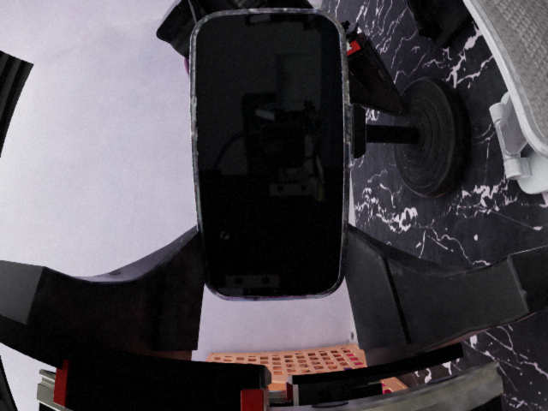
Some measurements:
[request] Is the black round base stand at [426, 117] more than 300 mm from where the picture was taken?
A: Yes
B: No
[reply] B: No
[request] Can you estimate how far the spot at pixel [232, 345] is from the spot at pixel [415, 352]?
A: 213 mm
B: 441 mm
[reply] B: 441 mm
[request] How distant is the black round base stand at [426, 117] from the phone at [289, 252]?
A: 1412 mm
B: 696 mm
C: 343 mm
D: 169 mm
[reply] D: 169 mm
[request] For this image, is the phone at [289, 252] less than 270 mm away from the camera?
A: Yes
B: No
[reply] A: Yes
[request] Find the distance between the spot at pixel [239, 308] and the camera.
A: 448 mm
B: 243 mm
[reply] A: 448 mm
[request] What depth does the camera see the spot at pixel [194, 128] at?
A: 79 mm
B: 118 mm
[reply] B: 118 mm
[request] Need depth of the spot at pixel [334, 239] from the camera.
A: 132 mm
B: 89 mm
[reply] A: 132 mm
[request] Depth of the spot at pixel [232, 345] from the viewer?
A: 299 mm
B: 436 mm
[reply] B: 436 mm
